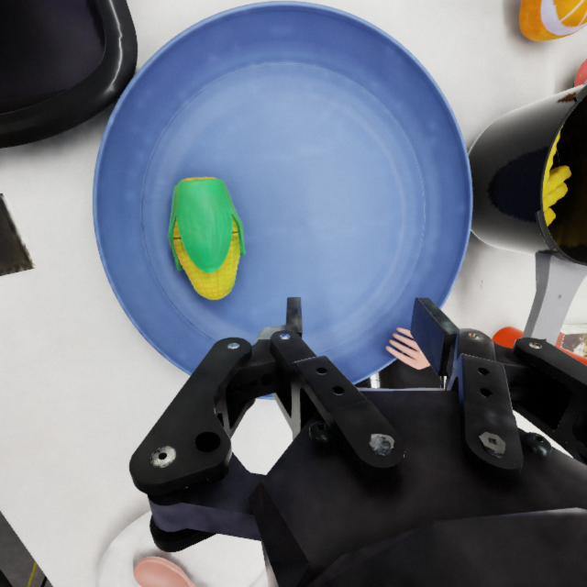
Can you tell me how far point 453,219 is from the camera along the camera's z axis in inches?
9.63

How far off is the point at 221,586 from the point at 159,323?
291 millimetres

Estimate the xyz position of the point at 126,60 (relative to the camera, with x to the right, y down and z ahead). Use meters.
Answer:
(-0.091, -0.127, 0.176)

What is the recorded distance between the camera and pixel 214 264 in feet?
0.639

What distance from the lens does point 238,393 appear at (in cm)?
11.9

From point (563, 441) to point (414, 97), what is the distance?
8.36 inches

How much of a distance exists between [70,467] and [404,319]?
0.296 metres

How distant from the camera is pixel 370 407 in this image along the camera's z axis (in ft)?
0.272

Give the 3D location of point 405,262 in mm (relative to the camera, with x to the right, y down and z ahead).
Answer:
(92, -25, 266)

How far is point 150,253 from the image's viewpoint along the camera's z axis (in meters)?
0.223

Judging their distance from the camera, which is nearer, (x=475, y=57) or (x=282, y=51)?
(x=282, y=51)

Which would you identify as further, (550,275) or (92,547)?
(92,547)

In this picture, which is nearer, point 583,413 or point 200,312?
point 583,413

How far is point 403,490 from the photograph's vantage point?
69 mm

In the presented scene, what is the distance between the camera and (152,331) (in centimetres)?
21.7

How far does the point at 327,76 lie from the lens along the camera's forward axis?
21.7 centimetres
